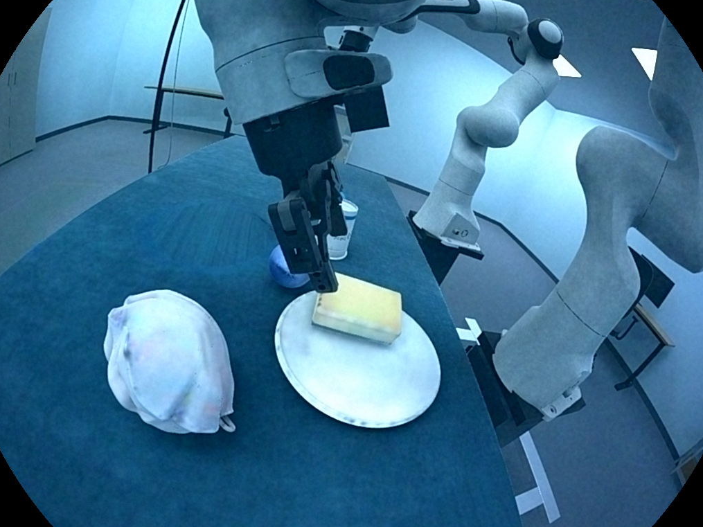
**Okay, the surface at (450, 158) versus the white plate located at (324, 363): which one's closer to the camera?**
The nearer one is the white plate located at (324, 363).

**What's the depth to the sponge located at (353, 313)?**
It's about 31.3 cm away.

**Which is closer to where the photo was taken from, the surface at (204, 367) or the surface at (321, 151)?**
Going with the surface at (204, 367).

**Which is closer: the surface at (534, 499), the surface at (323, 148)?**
The surface at (323, 148) sits closer.

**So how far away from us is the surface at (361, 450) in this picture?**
21.3 cm or so.

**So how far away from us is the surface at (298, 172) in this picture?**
I'd say 19.2 cm.

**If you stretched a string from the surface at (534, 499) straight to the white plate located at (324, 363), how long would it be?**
I'd say 108.5 cm.

